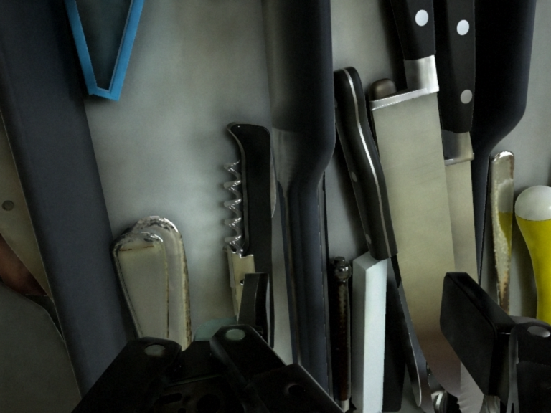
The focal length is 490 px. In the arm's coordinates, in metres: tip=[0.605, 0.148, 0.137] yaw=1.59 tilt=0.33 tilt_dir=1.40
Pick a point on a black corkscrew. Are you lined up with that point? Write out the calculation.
Black corkscrew: pixel (255, 216)
Where the gripper would land: (269, 212)
Error right in the picture ≈ -0.009 m
Error up in the picture ≈ 0.000 m
Picture right, in the arm's axes = (cos(yaw), sin(yaw)) = (cos(1.59), sin(1.59)) = (-0.019, 1.000)
Picture up, in the arm's axes = (-sin(yaw), cos(yaw)) = (-1.000, -0.019)
Move = error right · picture right + error up · picture up = -0.009 · (-0.019, 1.000) + 0.000 · (-1.000, -0.019) = (0.000, -0.009) m
New position = tip + move = (0.605, 0.148) + (0.000, -0.009) = (0.605, 0.139) m
Length of the move = √(0.000² + (-0.009)²) = 0.009 m
Lined up (within 0.02 m)? 0.009 < 0.02, so yes
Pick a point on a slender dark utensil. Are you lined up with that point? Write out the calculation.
Slender dark utensil: pixel (342, 343)
Where the gripper would land: (269, 212)
Error right in the picture ≈ 0.041 m
Error up in the picture ≈ -0.083 m
Picture right, in the arm's axes = (cos(yaw), sin(yaw)) = (cos(1.59), sin(1.59)) = (-0.019, 1.000)
Picture up, in the arm's axes = (-sin(yaw), cos(yaw)) = (-1.000, -0.019)
Move = error right · picture right + error up · picture up = 0.041 · (-0.019, 1.000) + (-0.083) · (-1.000, -0.019) = (0.082, 0.043) m
New position = tip + move = (0.605, 0.148) + (0.082, 0.043) = (0.687, 0.191) m
Length of the move = √(0.082² + 0.043²) = 0.093 m
Lined up (within 0.02 m)? 0.093 ≥ 0.02, so no
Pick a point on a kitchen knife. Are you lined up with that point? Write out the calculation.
Kitchen knife: pixel (351, 95)
Where the gripper would land: (269, 212)
Error right in the picture ≈ 0.036 m
Error up in the picture ≈ 0.057 m
Picture right, in the arm's axes = (cos(yaw), sin(yaw)) = (cos(1.59), sin(1.59)) = (-0.019, 1.000)
Picture up, in the arm's axes = (-sin(yaw), cos(yaw)) = (-1.000, -0.019)
Move = error right · picture right + error up · picture up = 0.036 · (-0.019, 1.000) + 0.057 · (-1.000, -0.019) = (-0.058, 0.035) m
New position = tip + move = (0.605, 0.148) + (-0.058, 0.035) = (0.547, 0.183) m
Length of the move = √((-0.058)² + 0.035²) = 0.068 m
Lined up (within 0.02 m)? 0.068 ≥ 0.02, so no
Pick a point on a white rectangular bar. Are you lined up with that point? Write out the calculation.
White rectangular bar: pixel (372, 305)
Where the gripper would land: (269, 212)
Error right in the picture ≈ 0.057 m
Error up in the picture ≈ -0.058 m
Picture right, in the arm's axes = (cos(yaw), sin(yaw)) = (cos(1.59), sin(1.59)) = (-0.019, 1.000)
Picture up, in the arm's axes = (-sin(yaw), cos(yaw)) = (-1.000, -0.019)
Move = error right · picture right + error up · picture up = 0.057 · (-0.019, 1.000) + (-0.058) · (-1.000, -0.019) = (0.057, 0.058) m
New position = tip + move = (0.605, 0.148) + (0.057, 0.058) = (0.662, 0.206) m
Length of the move = √(0.057² + 0.058²) = 0.081 m
Lined up (within 0.02 m)? 0.081 ≥ 0.02, so no
